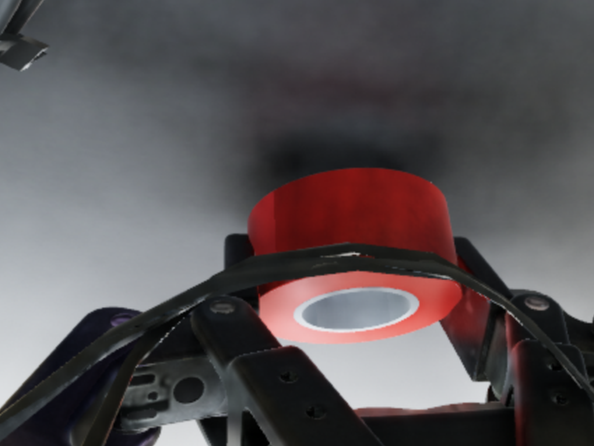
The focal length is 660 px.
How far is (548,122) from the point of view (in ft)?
0.490

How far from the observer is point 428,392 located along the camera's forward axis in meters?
0.377

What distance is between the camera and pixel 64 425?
0.286 feet

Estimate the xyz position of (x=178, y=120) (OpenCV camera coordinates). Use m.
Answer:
(-0.026, -0.022, 0.141)

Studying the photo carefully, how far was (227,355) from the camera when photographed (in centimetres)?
10.7

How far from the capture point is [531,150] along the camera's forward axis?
159 mm

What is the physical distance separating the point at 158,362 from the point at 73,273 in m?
0.107

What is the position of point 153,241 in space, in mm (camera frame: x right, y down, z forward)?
(-42, 6, 190)

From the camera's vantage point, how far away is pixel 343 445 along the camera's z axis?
8.2cm

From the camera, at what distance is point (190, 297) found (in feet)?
0.276

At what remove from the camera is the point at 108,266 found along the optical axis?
20.4cm

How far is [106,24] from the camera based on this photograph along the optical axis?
114mm

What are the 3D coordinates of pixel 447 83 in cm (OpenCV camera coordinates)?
(3.2, -2.9, 13.5)

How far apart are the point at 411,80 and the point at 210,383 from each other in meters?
0.073
